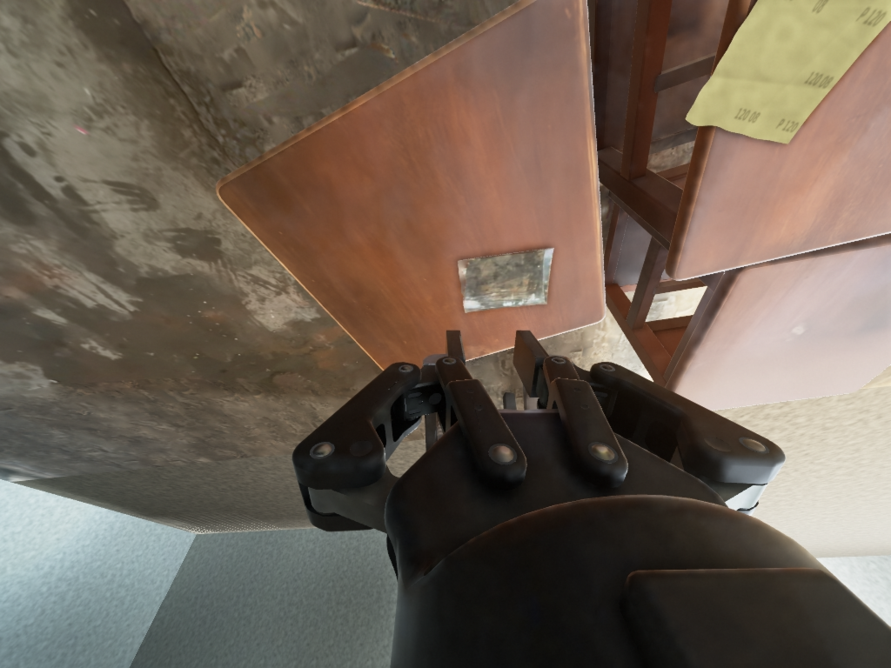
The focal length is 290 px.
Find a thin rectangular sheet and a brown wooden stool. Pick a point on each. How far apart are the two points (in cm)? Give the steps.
Thin rectangular sheet: at (483, 285), depth ≈ 42.7 cm
Brown wooden stool: at (318, 194), depth ≈ 33.6 cm
Gap across the image ≈ 21.9 cm
Depth gap = 42.7 - 33.6 = 9.1 cm
Straight-line distance = sqrt(gap across the image^2 + depth gap^2) = sqrt(21.9^2 + 9.1^2) = 23.7 cm
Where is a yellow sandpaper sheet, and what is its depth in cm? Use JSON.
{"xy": [766, 54], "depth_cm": 25.6}
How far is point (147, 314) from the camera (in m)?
1.100
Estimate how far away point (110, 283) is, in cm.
100.4
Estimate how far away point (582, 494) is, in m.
0.071
